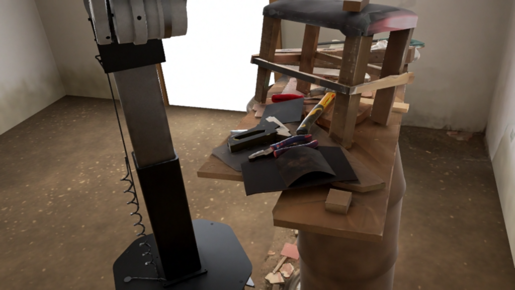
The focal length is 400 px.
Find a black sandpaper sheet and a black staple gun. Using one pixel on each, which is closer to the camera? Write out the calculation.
Black sandpaper sheet: at (291, 162), depth ≈ 88.1 cm
Black staple gun: at (269, 130), depth ≈ 102.4 cm
Comparison: 88.1 < 102.4
Answer: black sandpaper sheet
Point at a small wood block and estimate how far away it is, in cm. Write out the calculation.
Pixel: (336, 204)
Edges: (326, 199), (349, 203)
Size in the image = √((349 - 326)² + (203 - 199)²) = 23 px
Actual size ≈ 4.7 cm
Distance = focal length × actual size / size in the image = 400 × 4.7 / 23 = 81.7 cm
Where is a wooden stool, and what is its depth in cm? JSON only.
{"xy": [364, 31], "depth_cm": 88.1}
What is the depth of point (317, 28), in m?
1.23
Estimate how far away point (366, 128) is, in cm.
106.9
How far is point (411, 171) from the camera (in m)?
2.51
